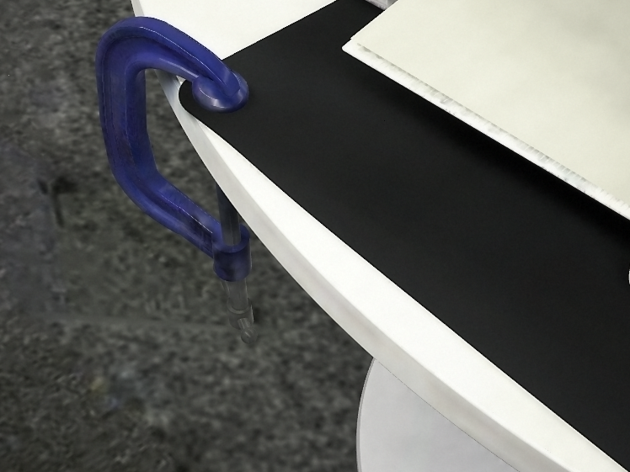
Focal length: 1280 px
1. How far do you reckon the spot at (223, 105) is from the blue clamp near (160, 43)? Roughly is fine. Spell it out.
five centimetres
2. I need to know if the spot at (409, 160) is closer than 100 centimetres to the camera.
yes
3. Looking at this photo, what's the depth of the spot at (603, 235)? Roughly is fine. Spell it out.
sixty-five centimetres
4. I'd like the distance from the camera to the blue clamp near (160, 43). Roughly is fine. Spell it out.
sixty-nine centimetres
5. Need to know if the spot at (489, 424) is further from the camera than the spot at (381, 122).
no
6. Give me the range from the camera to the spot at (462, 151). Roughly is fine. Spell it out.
sixty-eight centimetres
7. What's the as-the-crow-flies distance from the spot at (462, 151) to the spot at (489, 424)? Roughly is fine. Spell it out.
seventeen centimetres
